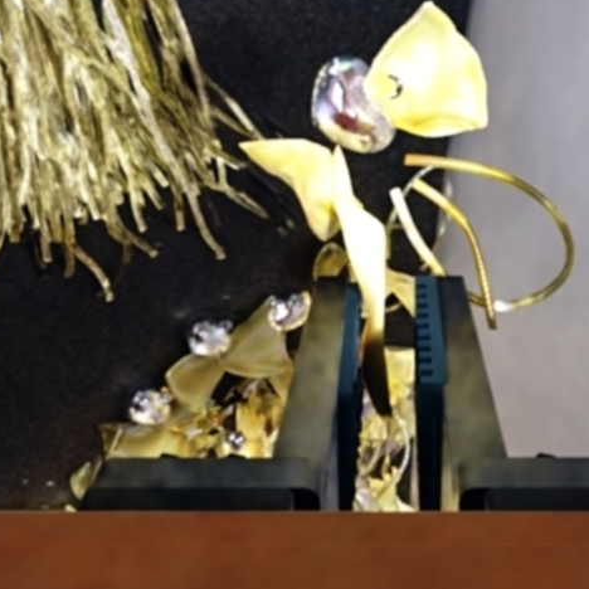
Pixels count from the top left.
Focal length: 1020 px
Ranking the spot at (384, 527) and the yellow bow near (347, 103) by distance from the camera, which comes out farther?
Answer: The yellow bow near (347, 103)
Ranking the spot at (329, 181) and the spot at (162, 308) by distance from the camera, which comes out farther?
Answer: The spot at (162, 308)
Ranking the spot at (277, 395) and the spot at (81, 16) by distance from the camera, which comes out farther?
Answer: The spot at (277, 395)
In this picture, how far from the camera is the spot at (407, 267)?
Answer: ~39.2 centimeters
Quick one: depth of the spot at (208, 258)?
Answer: ~36.2 centimeters
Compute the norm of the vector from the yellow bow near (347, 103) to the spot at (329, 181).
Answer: ~1.4 centimeters
